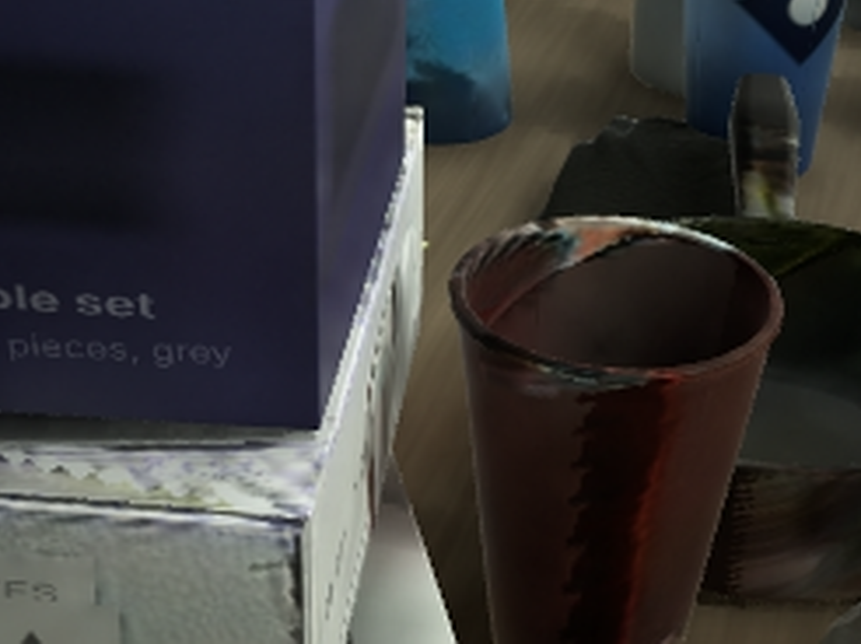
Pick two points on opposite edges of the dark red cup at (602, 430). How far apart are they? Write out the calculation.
Actual size ≈ 7.6 cm
Opposite edges: (469, 430), (745, 430)
Apparent size = 745 - 469 = 276 px
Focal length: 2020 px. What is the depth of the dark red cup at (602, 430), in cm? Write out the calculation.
Depth = focal length × actual size / apparent size = 2020 × 7.6 / 276 = 55.6 cm
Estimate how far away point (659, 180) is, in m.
0.876
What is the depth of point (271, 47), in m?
0.420
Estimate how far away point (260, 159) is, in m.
0.430
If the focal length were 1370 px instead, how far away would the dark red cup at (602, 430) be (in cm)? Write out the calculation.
Depth = focal length × actual size / apparent size = 1370 × 7.6 / 276 = 37.7 cm
